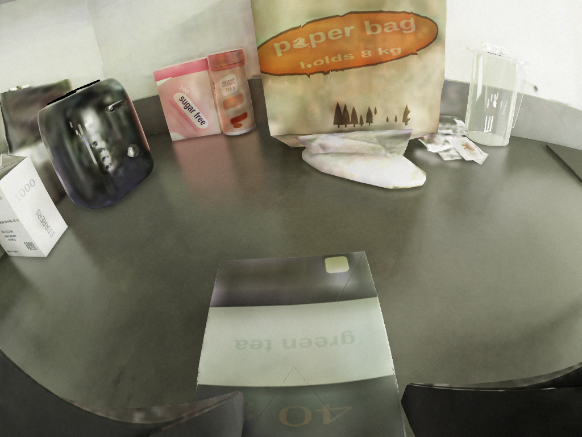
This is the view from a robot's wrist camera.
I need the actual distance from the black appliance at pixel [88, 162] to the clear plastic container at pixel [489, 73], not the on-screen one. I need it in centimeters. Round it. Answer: 66
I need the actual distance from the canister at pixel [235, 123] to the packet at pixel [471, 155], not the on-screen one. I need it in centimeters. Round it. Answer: 44
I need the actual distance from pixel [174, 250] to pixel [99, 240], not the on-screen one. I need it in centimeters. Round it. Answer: 14
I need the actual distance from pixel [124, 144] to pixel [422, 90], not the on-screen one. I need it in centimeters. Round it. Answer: 45
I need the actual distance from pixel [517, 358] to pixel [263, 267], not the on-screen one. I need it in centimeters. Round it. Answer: 22
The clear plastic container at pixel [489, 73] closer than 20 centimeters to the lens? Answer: no
